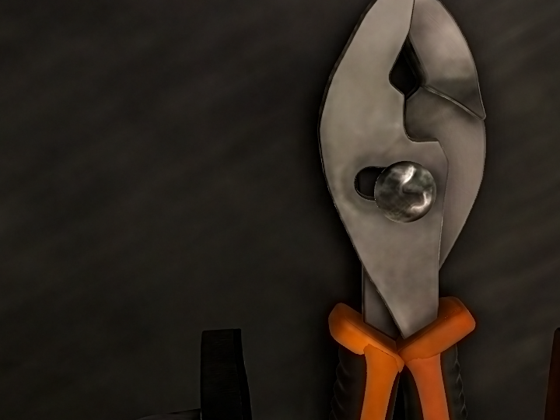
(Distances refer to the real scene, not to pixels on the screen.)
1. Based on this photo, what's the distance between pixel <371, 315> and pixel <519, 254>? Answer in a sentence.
In the real scene, pixel <371, 315> and pixel <519, 254> are separated by 4 cm, point to point.
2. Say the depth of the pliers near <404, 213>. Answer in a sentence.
In this image, the depth of the pliers near <404, 213> is roughly 20 cm.
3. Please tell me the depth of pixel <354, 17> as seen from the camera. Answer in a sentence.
As far as I can tell, pixel <354, 17> is 20 cm from the camera.
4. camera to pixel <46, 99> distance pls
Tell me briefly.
Pixel <46, 99> appears at a camera distance of 20 cm.
